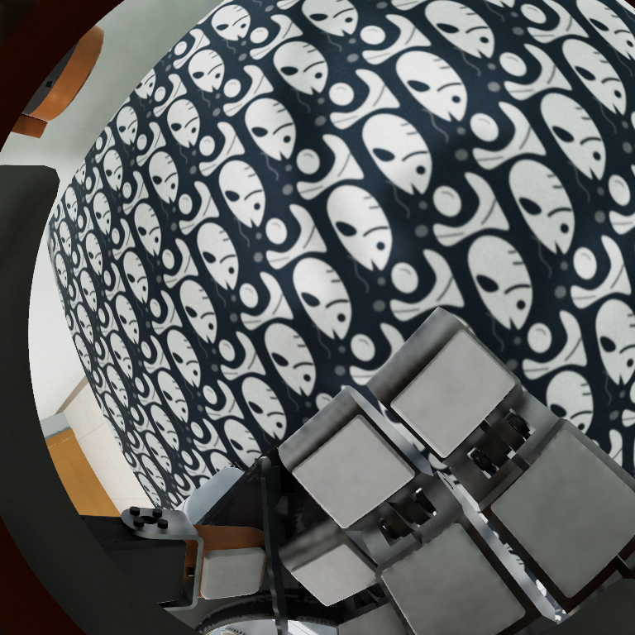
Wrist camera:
Q1. What's the depth of the point at column 392, row 180 in this frame? (in centimetres) Tell me briefly.
A1. Around 14.5 centimeters.

Q2. Any idea how far the point at column 380, row 541 is from the point at column 529, row 428? (in centimetres) Tell me briefly.
A2. Looks like 5.5 centimeters.

Q3. how much behind the point at column 63, row 517 is the point at column 380, row 541
(in centimetres) Tell me briefly.
A3. Around 7.0 centimeters deeper.

